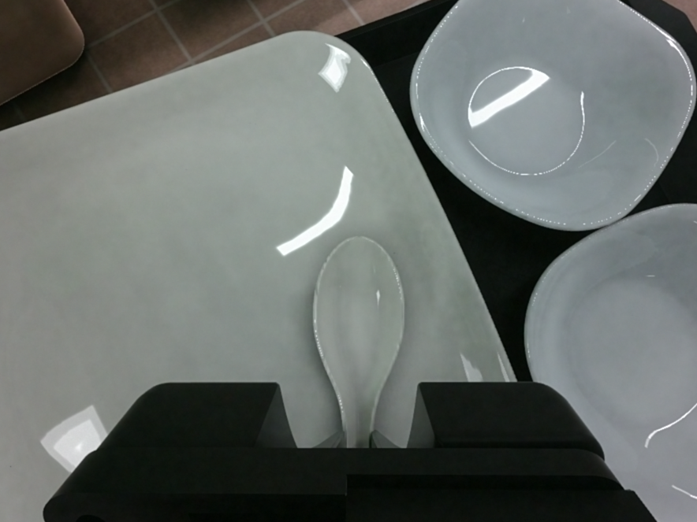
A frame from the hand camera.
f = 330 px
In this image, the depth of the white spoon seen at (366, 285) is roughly 15 cm.
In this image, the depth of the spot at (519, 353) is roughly 17 cm.
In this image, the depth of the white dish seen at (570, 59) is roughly 18 cm.
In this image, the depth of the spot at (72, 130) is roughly 16 cm.
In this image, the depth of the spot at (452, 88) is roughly 18 cm.
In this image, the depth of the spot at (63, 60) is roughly 18 cm.
